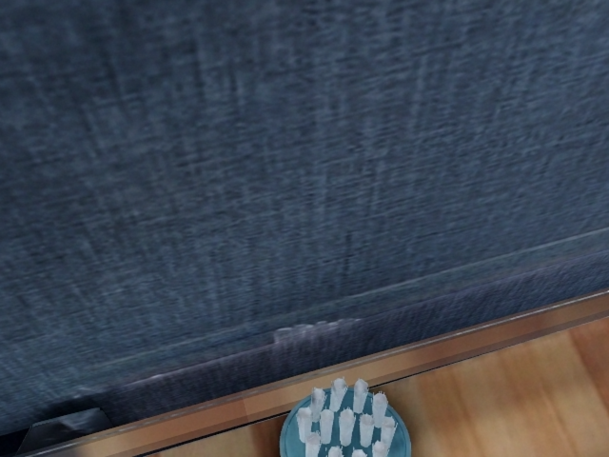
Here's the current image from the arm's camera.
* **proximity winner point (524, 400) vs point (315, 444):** point (315, 444)
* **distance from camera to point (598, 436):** 230 mm
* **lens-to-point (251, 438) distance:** 228 mm
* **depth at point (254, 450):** 226 mm
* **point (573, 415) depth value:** 233 mm
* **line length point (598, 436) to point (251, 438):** 117 mm
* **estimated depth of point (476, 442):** 229 mm
